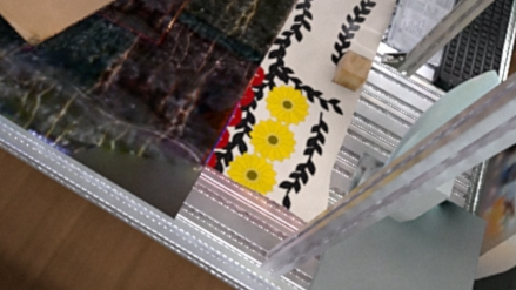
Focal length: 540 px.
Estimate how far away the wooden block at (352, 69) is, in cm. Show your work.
True size: about 6.7 cm
Endpoints: (345, 87), (359, 55)
Size in pixels = sqrt((359 - 345)^2 + (87 - 55)^2) = 35 px
Depth = focal length * true size / size in pixels = 540 * 6.7 / 35 = 103.4 cm
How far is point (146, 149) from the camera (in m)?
0.882
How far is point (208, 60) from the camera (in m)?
0.995
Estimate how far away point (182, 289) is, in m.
1.487
